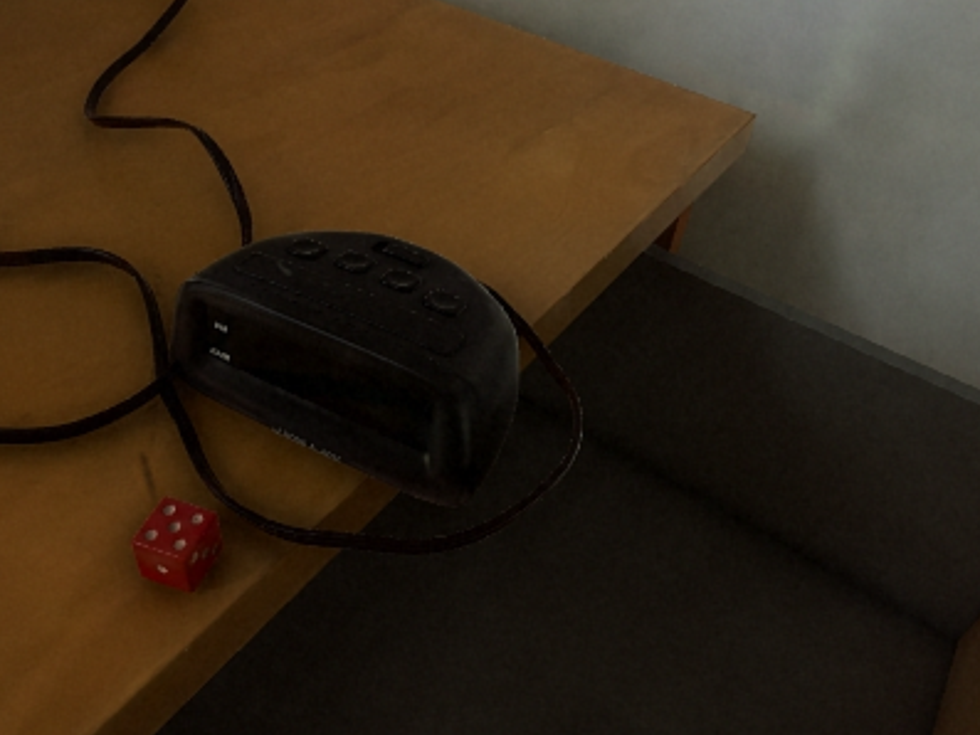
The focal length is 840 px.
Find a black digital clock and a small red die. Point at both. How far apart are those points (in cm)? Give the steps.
Black digital clock: at (381, 378), depth ~ 21.7 cm
Small red die: at (159, 543), depth ~ 19.7 cm
Gap in the image plane ~ 6.2 cm
Depth gap = 21.7 - 19.7 = 2.0 cm
Total distance = sqrt(gap in the image plane**2 + depth gap**2) = sqrt(6.2**2 + 2.0**2) = 6.5 cm
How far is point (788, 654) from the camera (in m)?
0.456
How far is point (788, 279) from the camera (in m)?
0.543
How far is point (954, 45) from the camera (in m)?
0.421
